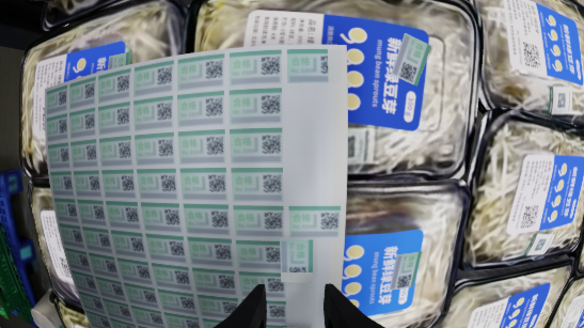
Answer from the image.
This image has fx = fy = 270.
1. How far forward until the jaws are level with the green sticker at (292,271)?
Roughly 0.031 metres
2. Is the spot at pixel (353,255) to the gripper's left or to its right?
Right
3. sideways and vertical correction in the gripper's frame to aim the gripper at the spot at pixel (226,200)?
Left by 0.034 metres, up by 0.027 metres
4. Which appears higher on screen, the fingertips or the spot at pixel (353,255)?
The spot at pixel (353,255)
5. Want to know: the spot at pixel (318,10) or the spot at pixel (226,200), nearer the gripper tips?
The spot at pixel (226,200)
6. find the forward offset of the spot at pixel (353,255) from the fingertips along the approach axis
Roughly 0.037 metres
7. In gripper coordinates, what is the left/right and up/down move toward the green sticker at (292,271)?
Left by 0.001 metres, down by 0.011 metres
